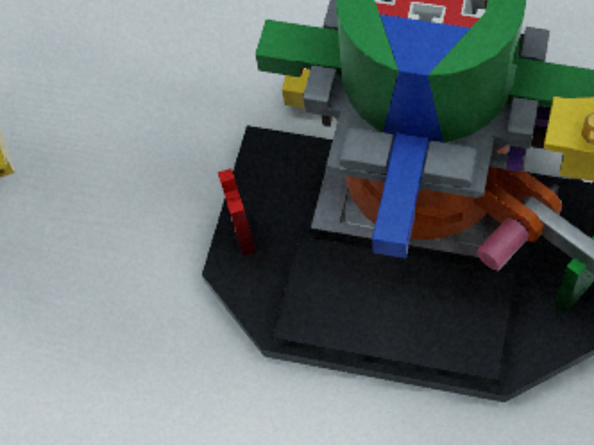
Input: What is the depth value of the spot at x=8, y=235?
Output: 593 mm
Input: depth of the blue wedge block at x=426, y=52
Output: 427 mm
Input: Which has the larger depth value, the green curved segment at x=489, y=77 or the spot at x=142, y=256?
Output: the spot at x=142, y=256
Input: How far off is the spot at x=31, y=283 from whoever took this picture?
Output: 579 mm
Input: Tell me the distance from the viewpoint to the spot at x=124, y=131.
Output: 617 mm
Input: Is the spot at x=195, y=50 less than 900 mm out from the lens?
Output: yes
